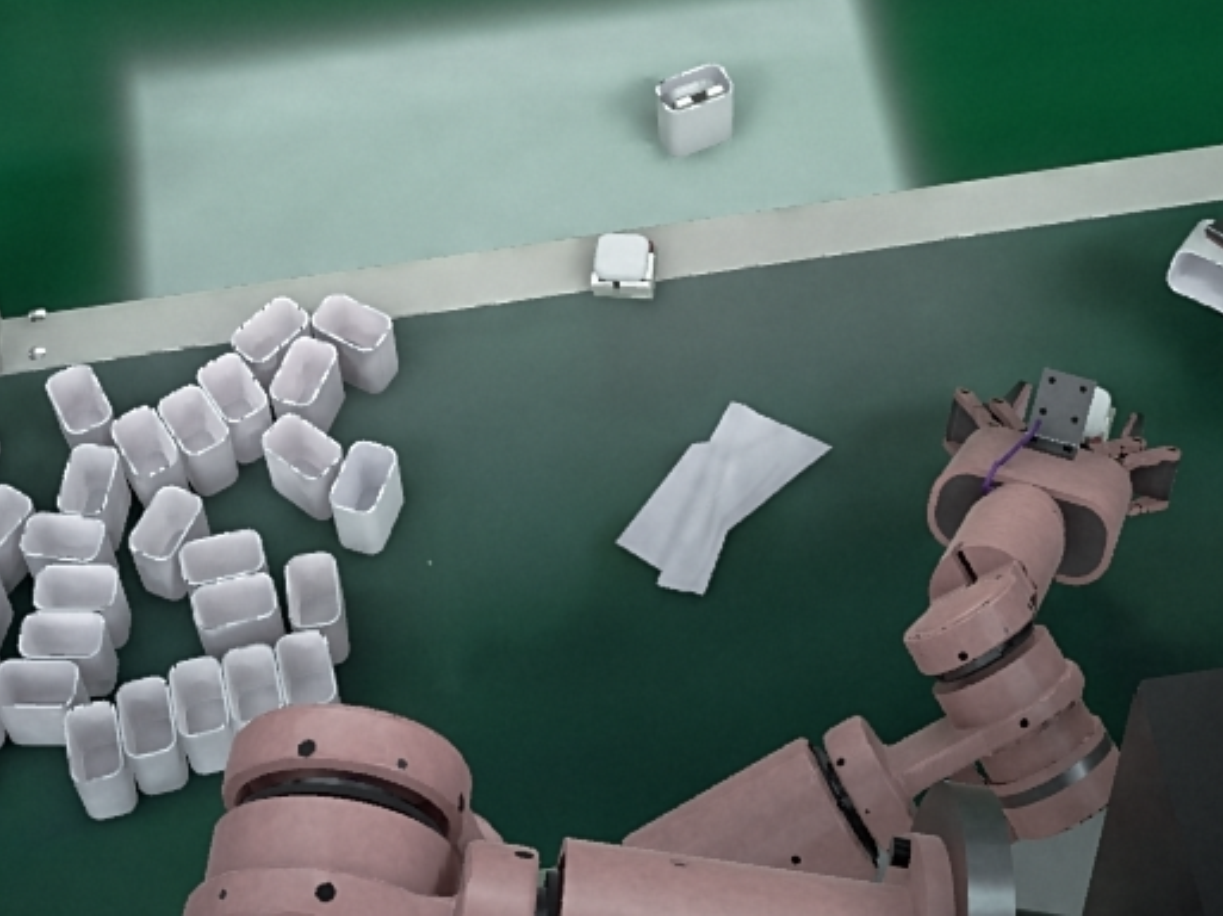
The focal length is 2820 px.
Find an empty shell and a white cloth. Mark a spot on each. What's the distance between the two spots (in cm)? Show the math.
Empty shell: pixel (318, 607), depth ~ 153.0 cm
White cloth: pixel (668, 528), depth ~ 155.0 cm
Offset across the image ~ 19.5 cm
Depth offset = 155.0 - 153.0 = 2.0 cm
Total distance = sqrt(offset across the image**2 + depth offset**2) = sqrt(19.5**2 + 2.0**2) = 19.6 cm
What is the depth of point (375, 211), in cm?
170.7
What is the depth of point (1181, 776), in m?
0.894
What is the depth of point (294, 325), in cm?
162.0
